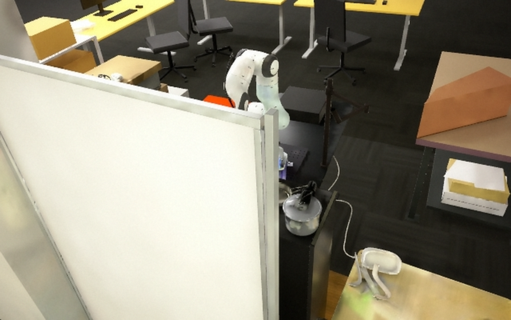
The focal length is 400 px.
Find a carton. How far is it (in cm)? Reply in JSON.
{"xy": [455, 101], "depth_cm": 250.6}
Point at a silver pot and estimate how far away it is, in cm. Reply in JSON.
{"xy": [289, 222], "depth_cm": 135.8}
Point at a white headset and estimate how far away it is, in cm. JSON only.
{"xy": [372, 259], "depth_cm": 187.5}
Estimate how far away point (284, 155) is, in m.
2.373
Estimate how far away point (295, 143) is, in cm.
260.3
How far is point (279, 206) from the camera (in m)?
1.488
